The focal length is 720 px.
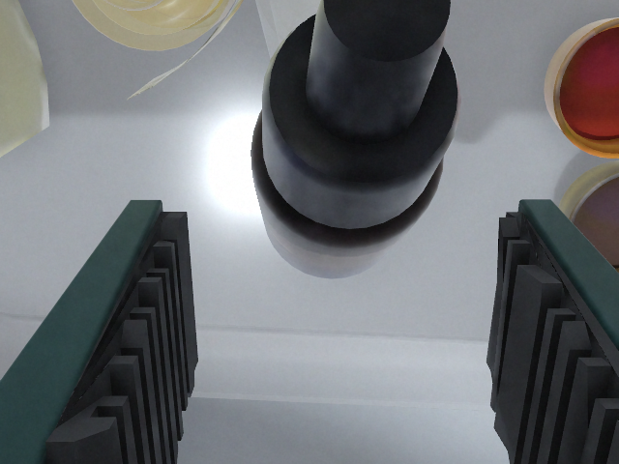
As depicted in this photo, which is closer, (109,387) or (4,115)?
(109,387)

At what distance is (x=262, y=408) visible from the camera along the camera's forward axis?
0.578 feet

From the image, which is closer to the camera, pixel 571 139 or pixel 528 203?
pixel 528 203

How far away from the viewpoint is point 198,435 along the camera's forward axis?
17.9cm

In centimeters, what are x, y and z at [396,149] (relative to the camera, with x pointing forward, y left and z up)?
(7.8, -0.9, 0.9)

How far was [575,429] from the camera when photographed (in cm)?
6.3

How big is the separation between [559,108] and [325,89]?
0.08 metres

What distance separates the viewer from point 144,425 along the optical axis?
65mm

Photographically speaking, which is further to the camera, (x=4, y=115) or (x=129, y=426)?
(x=4, y=115)

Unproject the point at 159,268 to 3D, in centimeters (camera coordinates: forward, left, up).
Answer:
(8.0, 1.7, -0.4)

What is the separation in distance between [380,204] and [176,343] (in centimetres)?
2.9

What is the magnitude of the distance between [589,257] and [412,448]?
116 mm

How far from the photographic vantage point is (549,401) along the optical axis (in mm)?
69

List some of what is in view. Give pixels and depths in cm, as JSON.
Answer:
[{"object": "small bottle", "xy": [149, 33], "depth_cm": 10.6}]

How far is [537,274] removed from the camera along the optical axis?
0.245 feet

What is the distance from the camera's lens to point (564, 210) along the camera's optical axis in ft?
0.49

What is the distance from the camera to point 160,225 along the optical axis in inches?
3.29
